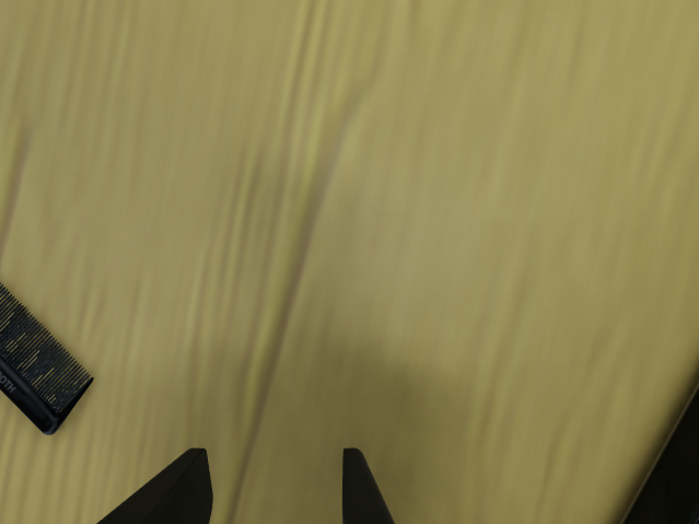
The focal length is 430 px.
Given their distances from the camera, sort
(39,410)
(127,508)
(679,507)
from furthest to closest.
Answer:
(39,410)
(679,507)
(127,508)

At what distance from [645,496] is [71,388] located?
0.670ft

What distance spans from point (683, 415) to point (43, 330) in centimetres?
22.7

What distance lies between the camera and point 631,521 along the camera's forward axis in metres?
0.14

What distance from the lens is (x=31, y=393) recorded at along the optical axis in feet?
0.51

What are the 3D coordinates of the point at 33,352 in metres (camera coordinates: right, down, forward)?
(-0.117, 0.033, 0.157)

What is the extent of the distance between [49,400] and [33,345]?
0.02 meters

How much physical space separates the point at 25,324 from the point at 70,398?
32 millimetres

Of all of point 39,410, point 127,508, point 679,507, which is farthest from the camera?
point 39,410

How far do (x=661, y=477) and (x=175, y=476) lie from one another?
0.15 metres

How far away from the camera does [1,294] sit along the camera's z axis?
157mm

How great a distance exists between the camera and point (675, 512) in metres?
0.13

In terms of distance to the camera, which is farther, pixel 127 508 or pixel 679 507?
pixel 679 507

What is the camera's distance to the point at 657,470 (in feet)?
0.47

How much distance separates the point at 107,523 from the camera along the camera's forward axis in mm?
55

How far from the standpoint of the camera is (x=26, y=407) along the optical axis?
156 mm

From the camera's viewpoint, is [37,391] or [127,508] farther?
[37,391]

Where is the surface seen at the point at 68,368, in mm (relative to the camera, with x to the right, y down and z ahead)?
(-104, 39, 157)

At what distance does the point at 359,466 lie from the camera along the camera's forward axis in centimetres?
7.1

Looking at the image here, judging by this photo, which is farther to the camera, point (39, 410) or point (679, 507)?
point (39, 410)

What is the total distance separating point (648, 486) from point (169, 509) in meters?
0.16

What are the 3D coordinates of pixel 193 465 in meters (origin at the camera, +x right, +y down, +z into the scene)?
(-0.027, 0.034, 0.072)

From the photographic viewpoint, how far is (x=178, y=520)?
0.07 metres
